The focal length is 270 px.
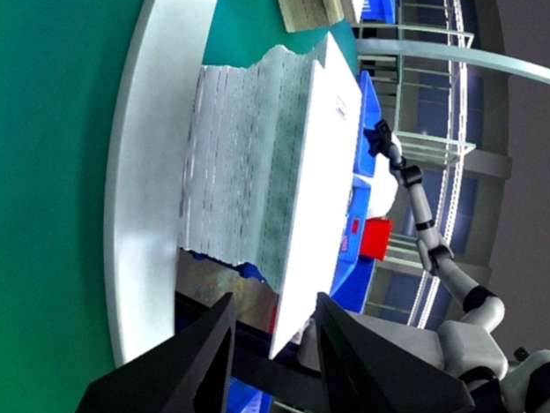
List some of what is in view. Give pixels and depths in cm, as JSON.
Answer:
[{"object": "white rectangular sheet", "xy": [331, 168], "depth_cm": 16.0}, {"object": "big blue crate", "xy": [361, 206], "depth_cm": 133.5}]

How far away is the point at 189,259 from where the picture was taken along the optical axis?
53.45 inches

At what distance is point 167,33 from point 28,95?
98 mm

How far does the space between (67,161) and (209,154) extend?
108mm

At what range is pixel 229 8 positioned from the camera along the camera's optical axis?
0.739 feet

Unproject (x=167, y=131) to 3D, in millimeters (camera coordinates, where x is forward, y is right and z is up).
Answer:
(170, -73, 51)

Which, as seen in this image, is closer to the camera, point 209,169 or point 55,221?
point 55,221

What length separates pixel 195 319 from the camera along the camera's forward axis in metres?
0.639

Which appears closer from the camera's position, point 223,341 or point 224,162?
point 223,341

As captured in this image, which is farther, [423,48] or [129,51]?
[423,48]

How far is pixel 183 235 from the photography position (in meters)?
0.216

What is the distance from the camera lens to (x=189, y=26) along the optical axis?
16.0 centimetres

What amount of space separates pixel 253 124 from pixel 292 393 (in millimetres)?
574

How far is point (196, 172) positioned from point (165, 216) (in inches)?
1.78

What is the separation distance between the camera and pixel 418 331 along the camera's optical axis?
1.604 feet

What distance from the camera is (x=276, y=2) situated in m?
0.294

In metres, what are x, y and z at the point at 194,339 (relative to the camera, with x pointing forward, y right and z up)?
(0.066, -0.022, -0.036)

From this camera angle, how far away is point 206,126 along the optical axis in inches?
7.93
